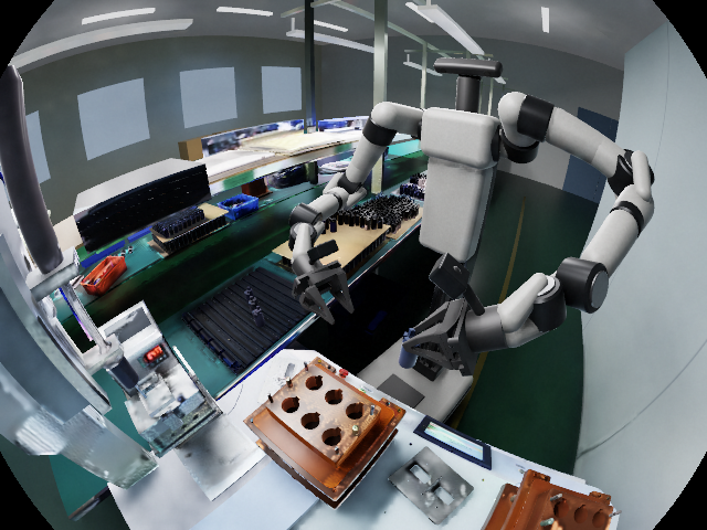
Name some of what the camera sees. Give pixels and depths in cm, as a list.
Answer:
- blue bin [233, 214]: 142.1 cm
- black trays [93, 205]: 39.9 cm
- orange fixture [310, 448]: 35.0 cm
- metallic plate [417, 496]: 37.8 cm

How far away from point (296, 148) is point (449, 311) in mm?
965

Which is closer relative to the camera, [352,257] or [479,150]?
[479,150]

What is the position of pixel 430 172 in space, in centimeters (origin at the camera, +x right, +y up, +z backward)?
(20.8, 25.0, -69.9)

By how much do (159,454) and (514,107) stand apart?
0.887 meters

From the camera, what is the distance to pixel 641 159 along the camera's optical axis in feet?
0.819

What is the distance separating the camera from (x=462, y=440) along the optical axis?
1.772 ft

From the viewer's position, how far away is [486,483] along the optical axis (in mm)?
392

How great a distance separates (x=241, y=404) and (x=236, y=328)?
0.275 meters

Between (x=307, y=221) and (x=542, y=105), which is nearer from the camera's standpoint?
(x=542, y=105)

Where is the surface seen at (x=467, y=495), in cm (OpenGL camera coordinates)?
(21.9, -44.2, -36.5)

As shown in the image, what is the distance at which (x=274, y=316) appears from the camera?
0.824m

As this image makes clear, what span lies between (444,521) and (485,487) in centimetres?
11.2

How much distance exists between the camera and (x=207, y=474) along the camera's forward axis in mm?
392

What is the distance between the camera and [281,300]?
88.4 centimetres

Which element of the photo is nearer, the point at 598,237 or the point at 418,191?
the point at 598,237

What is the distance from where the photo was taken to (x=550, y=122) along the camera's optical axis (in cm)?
36.9

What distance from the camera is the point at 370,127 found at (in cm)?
65.4
